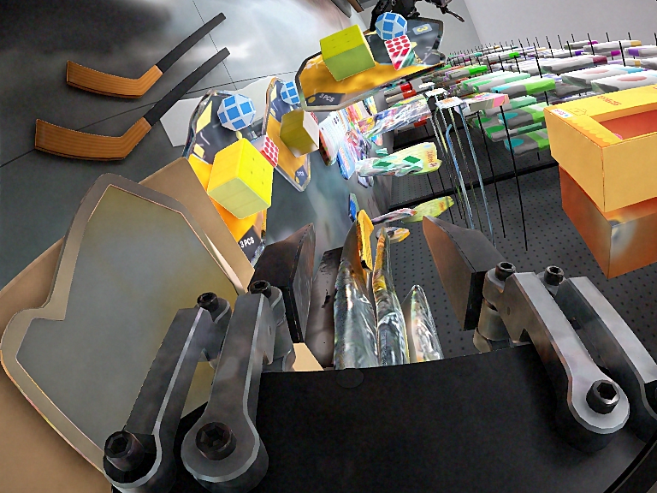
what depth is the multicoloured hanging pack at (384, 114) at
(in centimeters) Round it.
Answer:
84 centimeters
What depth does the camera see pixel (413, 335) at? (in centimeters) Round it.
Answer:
44 centimeters
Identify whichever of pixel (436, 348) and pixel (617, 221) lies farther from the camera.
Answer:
Pixel (436, 348)
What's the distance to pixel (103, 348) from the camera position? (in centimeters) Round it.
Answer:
11 centimeters
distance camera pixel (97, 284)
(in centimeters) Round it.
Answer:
11 centimeters
